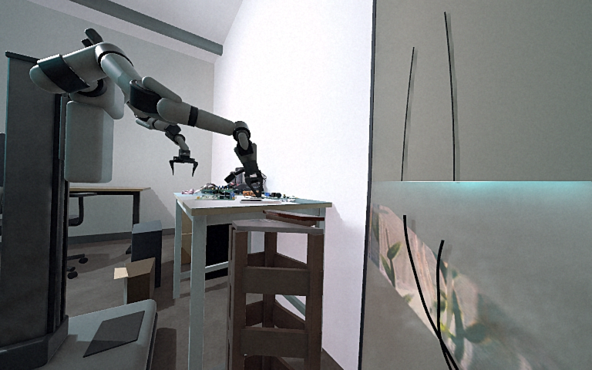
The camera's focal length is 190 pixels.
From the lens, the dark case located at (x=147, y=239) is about 55 inches away.
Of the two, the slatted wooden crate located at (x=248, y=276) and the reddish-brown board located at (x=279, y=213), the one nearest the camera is the slatted wooden crate.
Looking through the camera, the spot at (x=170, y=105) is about 22 inches away.
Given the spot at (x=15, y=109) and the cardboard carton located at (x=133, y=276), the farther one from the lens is the cardboard carton located at (x=133, y=276).
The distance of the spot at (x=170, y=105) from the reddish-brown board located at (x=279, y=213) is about 18 inches.
